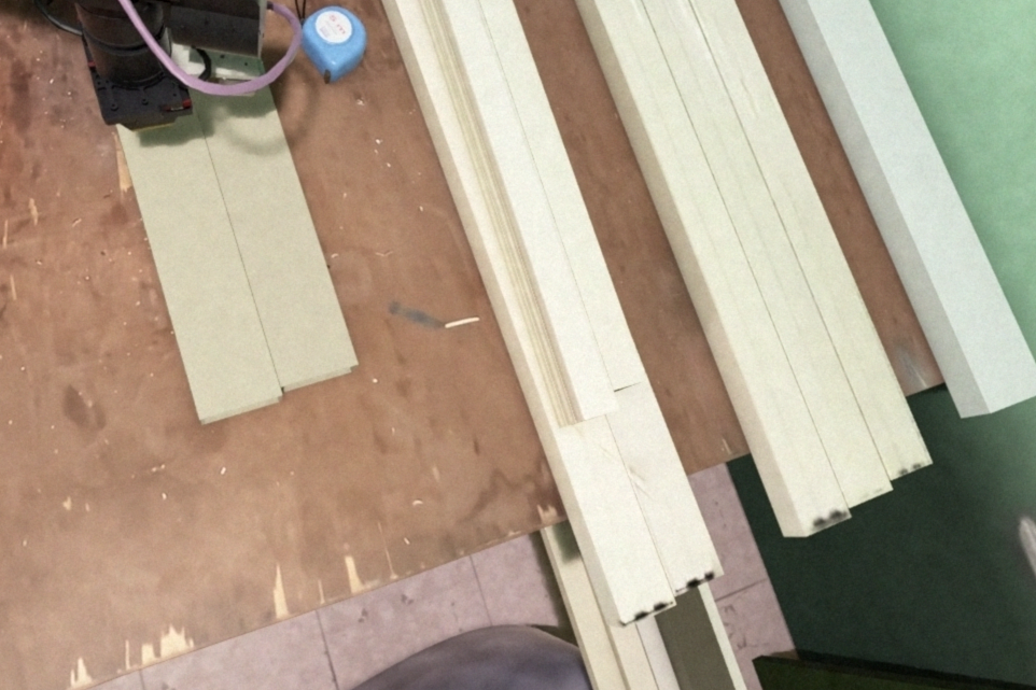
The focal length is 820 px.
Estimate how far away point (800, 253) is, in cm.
95.8
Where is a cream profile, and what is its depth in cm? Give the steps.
Position in the image: (189, 280)
Edges: (156, 268), (236, 244)
Size in the image = sqrt((236 - 156)^2 + (268 - 244)^2) = 84 px
Physical size ≈ 7.6 cm
Depth = focal length * physical size / size in the image = 820 * 7.6 / 84 = 74.2 cm
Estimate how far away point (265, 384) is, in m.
0.753
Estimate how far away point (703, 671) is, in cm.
112.9
